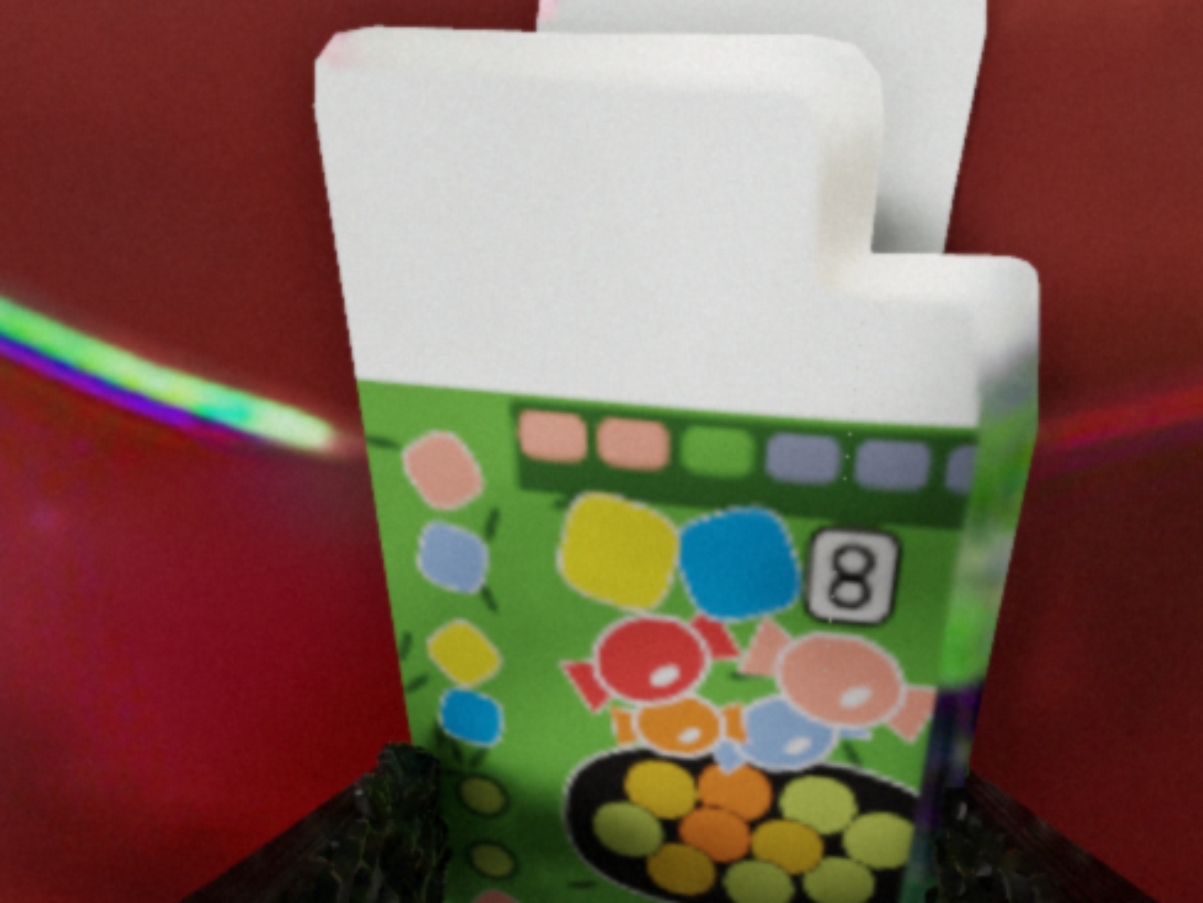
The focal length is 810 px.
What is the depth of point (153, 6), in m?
0.082
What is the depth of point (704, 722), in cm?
8.5
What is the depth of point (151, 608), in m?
0.121
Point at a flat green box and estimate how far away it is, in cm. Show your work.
Location: (741, 761)
Edge pixels: (391, 606), (1020, 510)
Size in pixels = √((1020 - 391)² + (606 - 510)²) = 636 px
Physical size ≈ 6.2 cm
Distance = focal length · physical size / size in pixels = 810 · 6.2 / 636 = 7.9 cm
